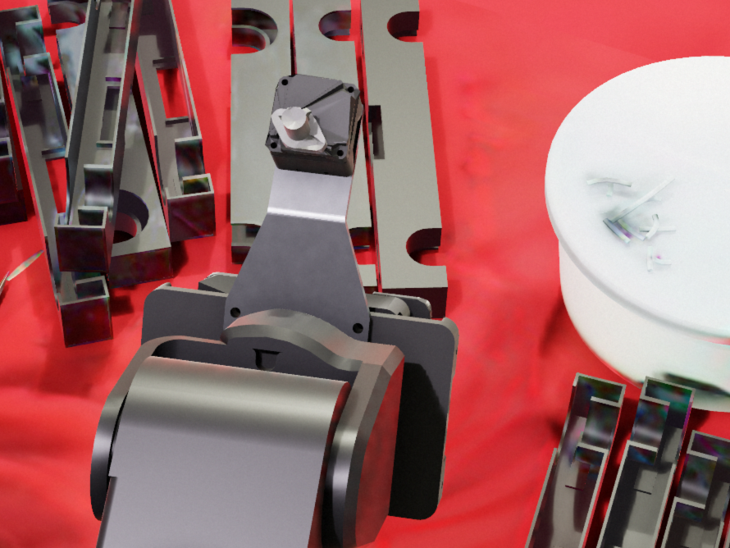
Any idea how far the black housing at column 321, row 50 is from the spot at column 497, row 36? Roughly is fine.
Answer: 10 cm.
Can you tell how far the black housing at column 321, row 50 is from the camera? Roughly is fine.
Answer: 97 cm.
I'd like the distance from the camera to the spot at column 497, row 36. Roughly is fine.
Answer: 101 cm.
